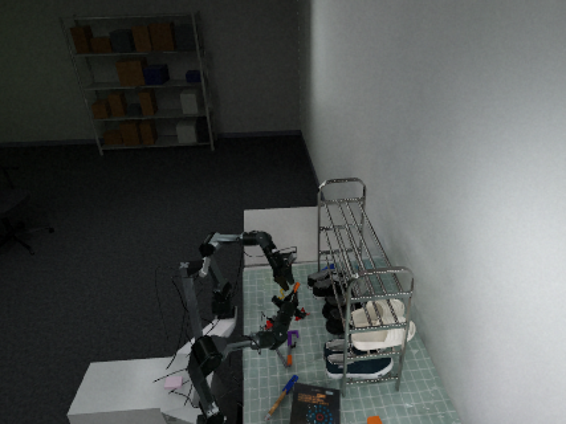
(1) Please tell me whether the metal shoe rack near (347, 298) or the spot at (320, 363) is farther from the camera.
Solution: The spot at (320, 363).
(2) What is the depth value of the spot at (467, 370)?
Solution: 1.33 meters.
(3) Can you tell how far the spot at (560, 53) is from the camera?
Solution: 0.81 meters.
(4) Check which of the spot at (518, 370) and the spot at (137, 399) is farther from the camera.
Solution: The spot at (137, 399).
